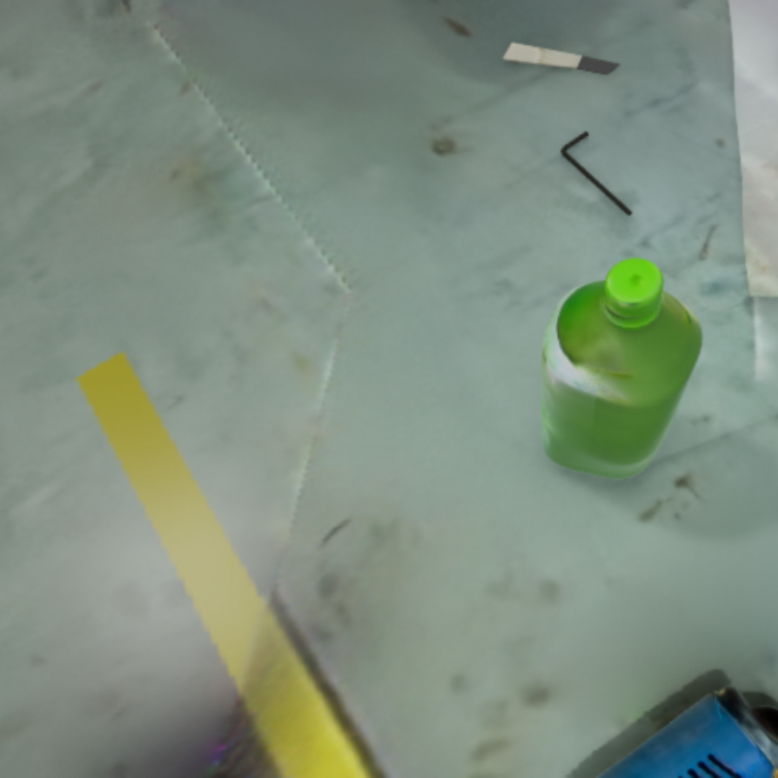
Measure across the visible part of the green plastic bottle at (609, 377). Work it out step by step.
Actual size: about 8.2 cm
Edges: (541, 362), (682, 395)
Apparent size = sqrt((682 - 541)^2 + (395 - 362)^2) = 145 px
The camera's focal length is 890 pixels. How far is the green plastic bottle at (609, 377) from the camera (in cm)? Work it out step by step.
Depth = focal length * actual size / apparent size = 890 * 8.2 / 145 = 50.3 cm
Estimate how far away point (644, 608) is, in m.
0.593
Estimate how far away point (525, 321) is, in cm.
70.0
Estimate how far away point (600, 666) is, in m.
0.580
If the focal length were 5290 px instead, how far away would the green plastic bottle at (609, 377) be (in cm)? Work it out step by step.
Depth = focal length * actual size / apparent size = 5290 * 8.2 / 145 = 299.2 cm
